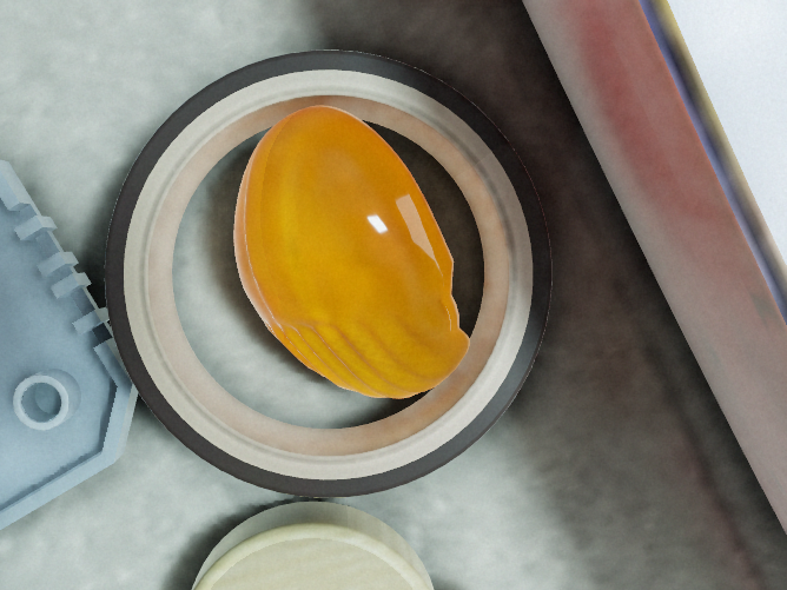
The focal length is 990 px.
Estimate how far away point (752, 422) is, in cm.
10.7
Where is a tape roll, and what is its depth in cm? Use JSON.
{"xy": [149, 227], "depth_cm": 10.7}
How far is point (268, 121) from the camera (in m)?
0.117
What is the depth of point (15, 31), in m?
0.123
